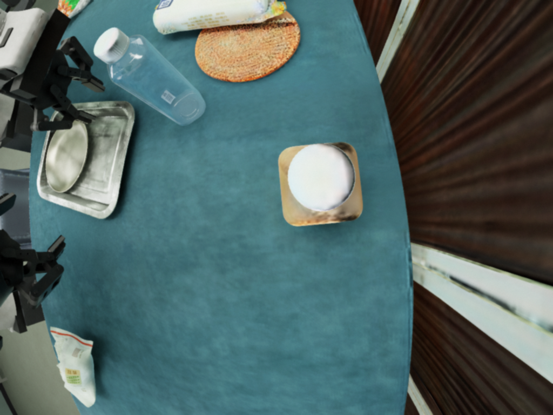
Question: Quick check: how far is the plate seen at (63, 144) from the clear water bottle seen at (153, 77)? Answer in a sentence.
Answer: It's about 32.5cm.

Question: i need the depth for the white package seen at (70, 343)
Tell me briefly.
Answer: Looks like 30.2cm.

Question: Would you say the spot at (262, 233) sits under 20cm away from the camera?
Answer: No.

Question: Of the clear water bottle seen at (153, 77) and the plate seen at (63, 144), which is a longer way from the camera? Answer in a sentence.
Answer: The plate is further away.

Question: Report the depth value at the spot at (98, 251). Tell me briefly.
Answer: Looks like 35.1cm.

